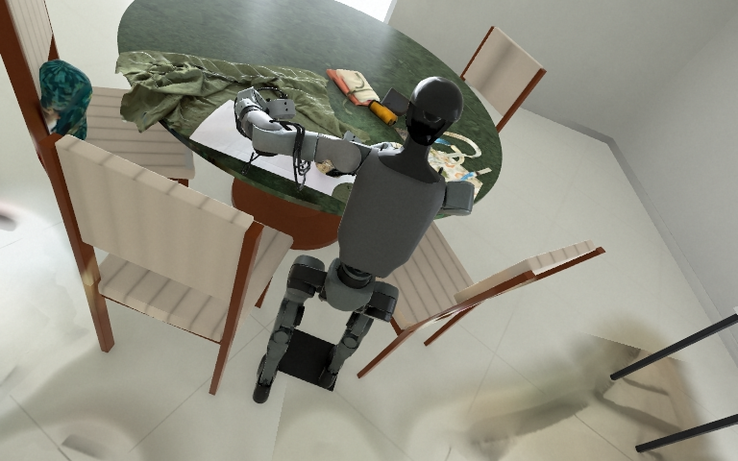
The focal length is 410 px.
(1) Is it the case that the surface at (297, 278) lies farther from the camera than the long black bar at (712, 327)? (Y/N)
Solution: N
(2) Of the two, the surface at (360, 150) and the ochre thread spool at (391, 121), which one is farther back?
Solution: The ochre thread spool at (391, 121)
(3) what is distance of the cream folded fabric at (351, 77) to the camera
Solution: 1.63 meters
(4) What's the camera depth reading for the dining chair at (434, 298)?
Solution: 1.55 meters
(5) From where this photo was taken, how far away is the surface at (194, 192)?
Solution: 0.79 meters
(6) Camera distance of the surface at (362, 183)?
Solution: 0.91 meters
